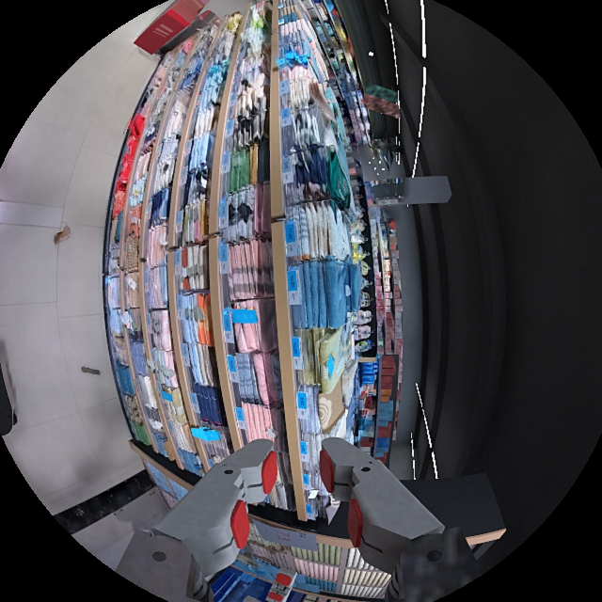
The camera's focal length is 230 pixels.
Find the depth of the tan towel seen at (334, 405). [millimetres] 672 mm.
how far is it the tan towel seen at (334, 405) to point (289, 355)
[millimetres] 239 mm.
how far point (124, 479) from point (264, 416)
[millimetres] 1555 mm.
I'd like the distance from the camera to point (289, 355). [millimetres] 622 mm.
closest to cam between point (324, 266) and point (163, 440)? Point (324, 266).
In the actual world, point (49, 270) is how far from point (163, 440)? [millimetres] 1257 mm.
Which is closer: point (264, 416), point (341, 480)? Point (341, 480).
